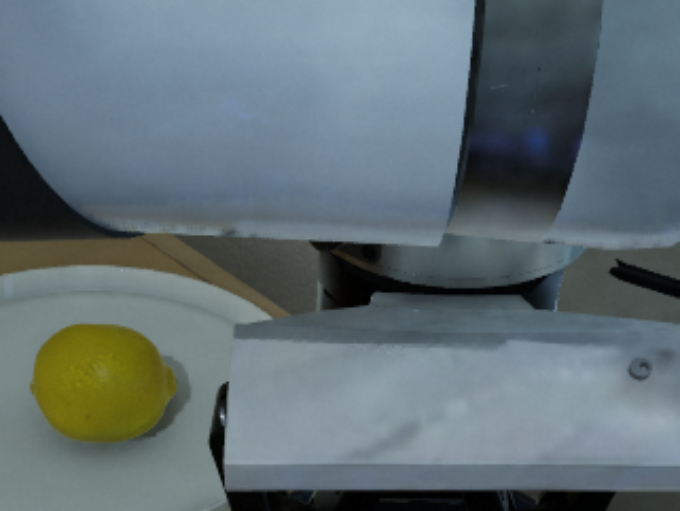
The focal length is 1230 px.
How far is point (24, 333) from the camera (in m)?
0.77
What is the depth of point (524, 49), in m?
0.19
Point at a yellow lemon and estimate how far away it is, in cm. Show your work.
Position in the image: (111, 386)
Endpoints: (29, 383), (177, 383)
Size in the image = 177 - 29 = 148 px
True size ≈ 8.0 cm
Distance = focal length · true size / size in the image = 1230 · 8.0 / 148 = 66.5 cm
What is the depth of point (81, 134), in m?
0.19
